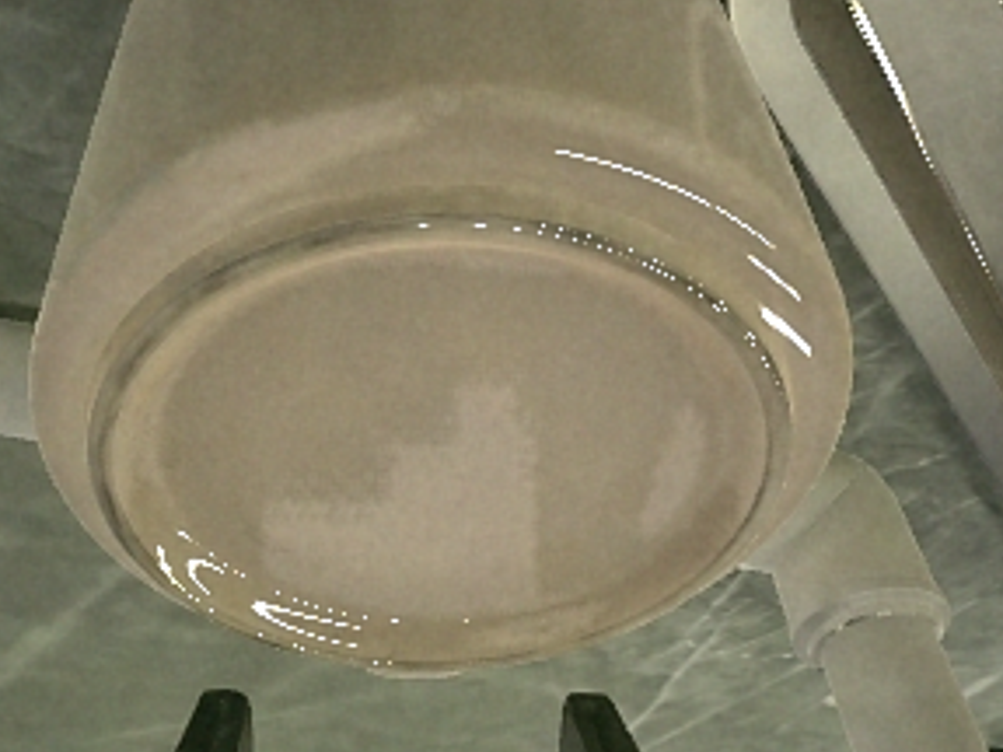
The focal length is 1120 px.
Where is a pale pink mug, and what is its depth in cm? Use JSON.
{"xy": [330, 190], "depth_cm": 9.2}
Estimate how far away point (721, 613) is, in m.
0.343
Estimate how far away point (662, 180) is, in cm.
9.2
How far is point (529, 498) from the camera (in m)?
0.122
